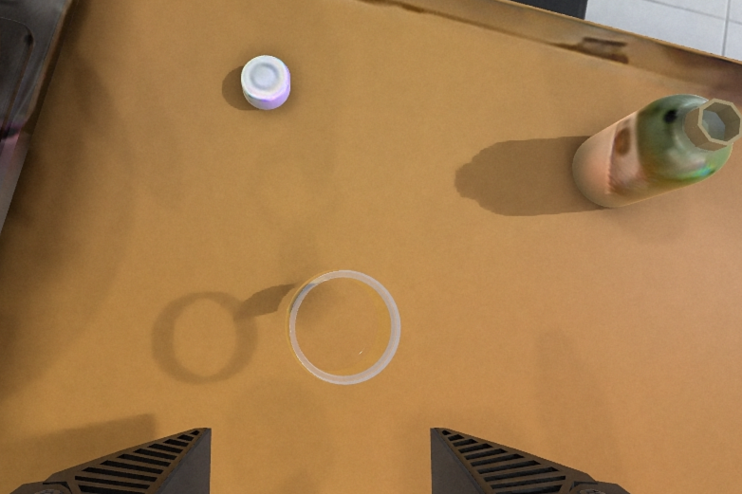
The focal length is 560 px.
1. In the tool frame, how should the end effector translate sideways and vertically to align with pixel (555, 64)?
right: 11.9cm and up: 16.4cm
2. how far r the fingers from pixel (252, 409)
9.7cm
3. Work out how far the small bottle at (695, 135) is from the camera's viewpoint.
20.7cm
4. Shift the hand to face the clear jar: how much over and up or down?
right: 1.2cm and up: 2.8cm
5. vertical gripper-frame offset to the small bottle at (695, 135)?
up: 10.7cm
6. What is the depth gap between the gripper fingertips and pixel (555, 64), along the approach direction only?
10.7cm
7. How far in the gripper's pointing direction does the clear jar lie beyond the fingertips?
9.6cm
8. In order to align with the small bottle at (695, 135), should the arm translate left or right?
right
